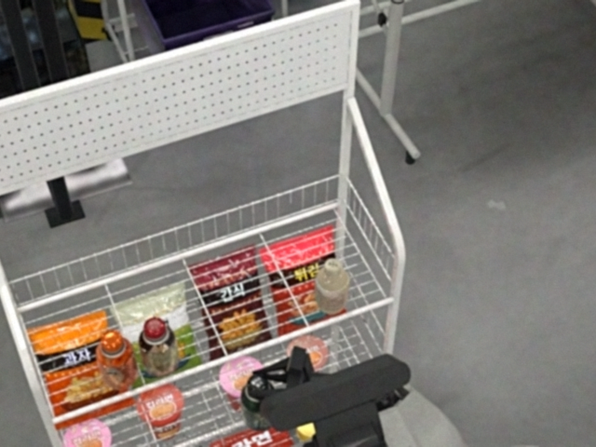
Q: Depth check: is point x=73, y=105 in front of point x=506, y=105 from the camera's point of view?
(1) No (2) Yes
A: 2
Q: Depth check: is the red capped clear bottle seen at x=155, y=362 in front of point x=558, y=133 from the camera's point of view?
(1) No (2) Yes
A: 2
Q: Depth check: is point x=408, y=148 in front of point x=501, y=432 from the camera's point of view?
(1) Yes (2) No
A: 2
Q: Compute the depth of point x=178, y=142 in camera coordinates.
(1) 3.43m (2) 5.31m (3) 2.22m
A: 1
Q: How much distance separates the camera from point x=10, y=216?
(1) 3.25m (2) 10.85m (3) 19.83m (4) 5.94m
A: 1
